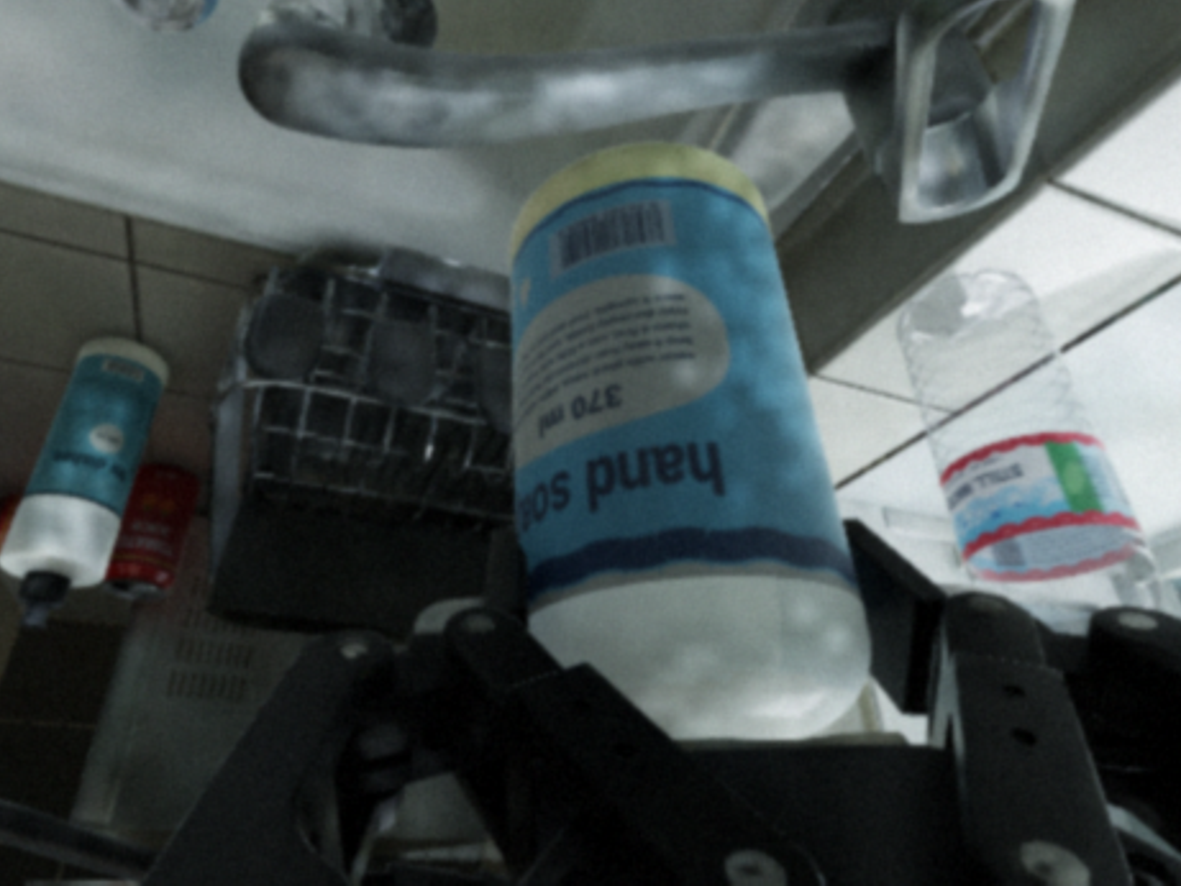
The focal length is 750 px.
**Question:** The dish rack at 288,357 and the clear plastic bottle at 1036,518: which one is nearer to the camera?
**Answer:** The clear plastic bottle

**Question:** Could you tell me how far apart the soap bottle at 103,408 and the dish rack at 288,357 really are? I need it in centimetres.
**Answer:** 23.7 centimetres

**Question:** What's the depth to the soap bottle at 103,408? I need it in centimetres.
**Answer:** 52.8 centimetres

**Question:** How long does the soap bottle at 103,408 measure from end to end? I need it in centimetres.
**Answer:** 17.6 centimetres

